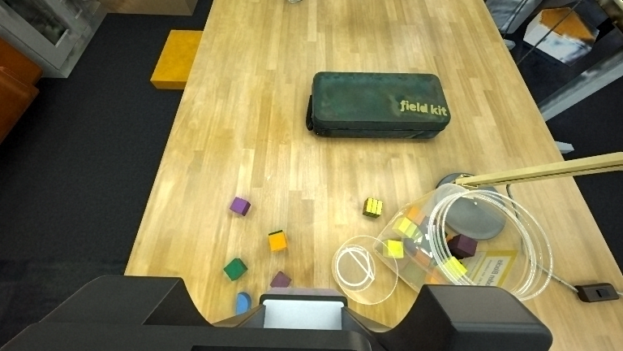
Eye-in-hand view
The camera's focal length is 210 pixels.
Am I right that the dark green case at pixel (334,98) is wider than 6.8 cm?
A: No
B: Yes
Answer:
B
How far does the camera sit from the lamp cable switch at pixel (583,291)?
A: 173 cm
B: 37 cm
C: 80 cm
Answer:
B
The dark green case at pixel (334,98), length end to end?
A: 17 cm
B: 10 cm
C: 5 cm
D: 30 cm
Answer:
D
Can you tell me whether the dark green case at pixel (334,98) or the small green cube at pixel (237,266) is closer to the camera?
A: the dark green case
B: the small green cube
Answer:
B
how far away is the desk lamp at pixel (603,162) from the camera in this shot
A: 10 cm
B: 26 cm
C: 16 cm
Answer:
B
